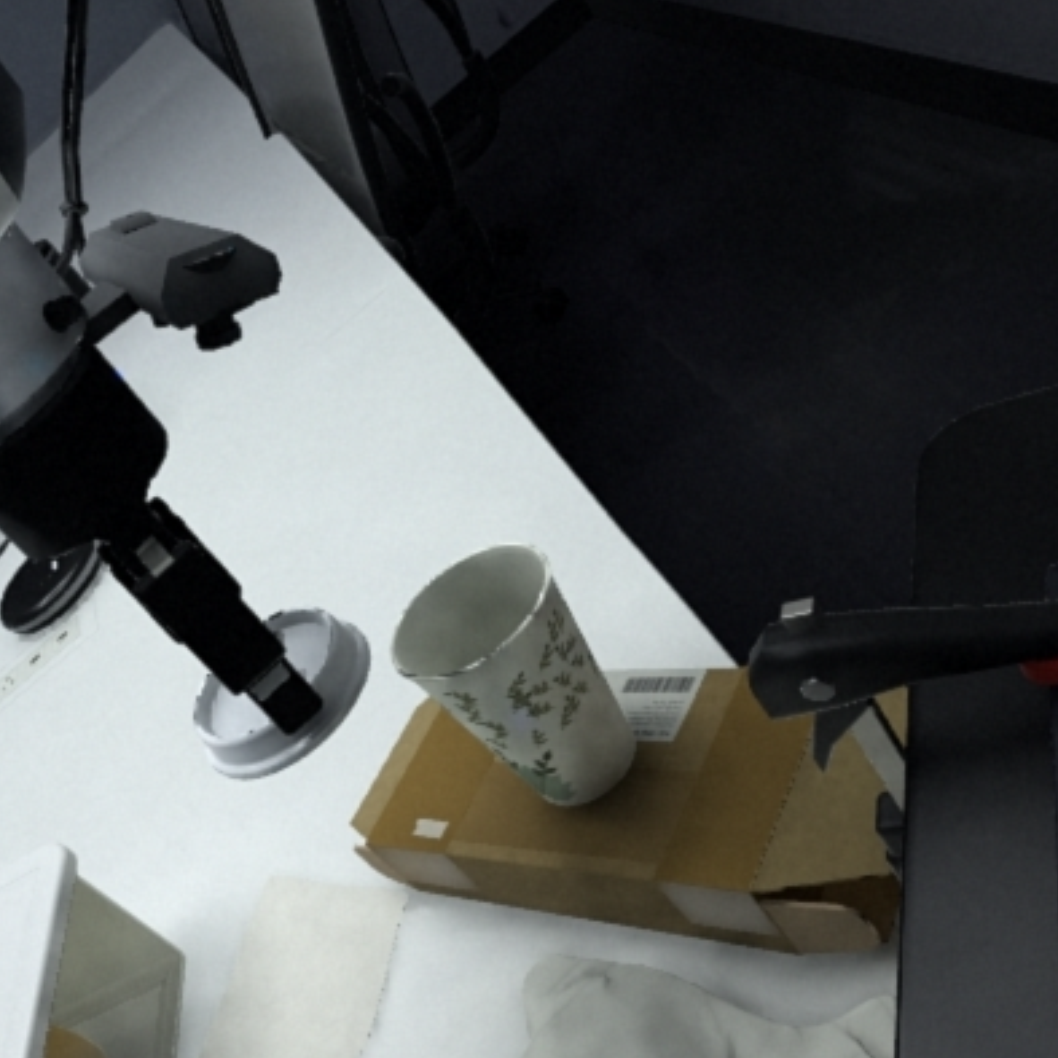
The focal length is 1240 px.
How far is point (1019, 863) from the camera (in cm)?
37.9
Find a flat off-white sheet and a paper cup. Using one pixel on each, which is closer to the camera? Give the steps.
Flat off-white sheet: pixel (310, 949), depth: about 75.6 cm
Paper cup: pixel (487, 632), depth: about 62.4 cm
Comparison: 62.4 < 75.6
Answer: paper cup
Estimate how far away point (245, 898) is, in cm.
82.6
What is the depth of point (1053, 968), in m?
0.355
